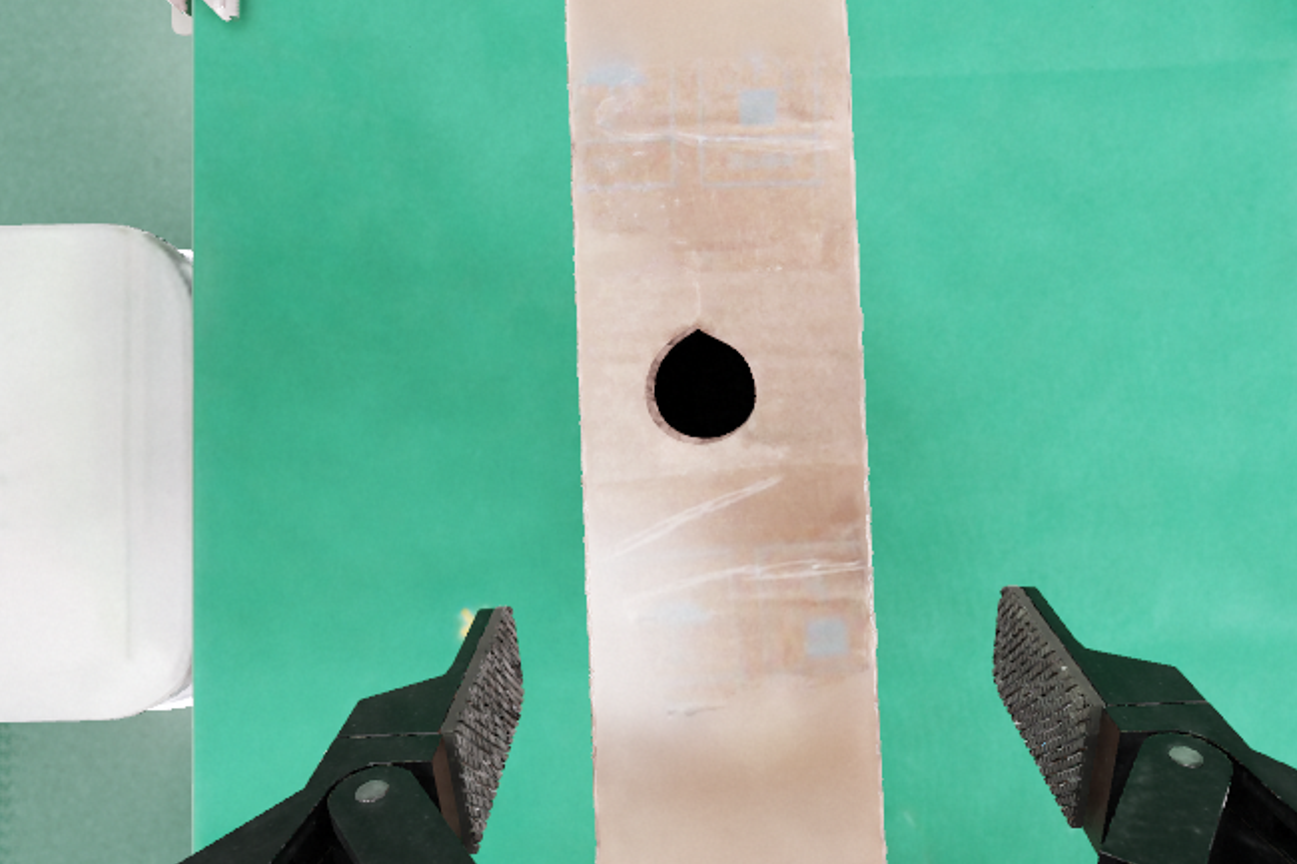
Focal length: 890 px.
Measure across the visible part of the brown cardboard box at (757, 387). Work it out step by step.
True span ≈ 5.1 cm
Edge pixels: (578, 394), (863, 384)
Span in pixels = √((863 − 578)² + (394 − 384)²) = 285 px
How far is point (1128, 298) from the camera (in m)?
0.408
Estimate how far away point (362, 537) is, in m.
0.401
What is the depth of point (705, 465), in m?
0.160
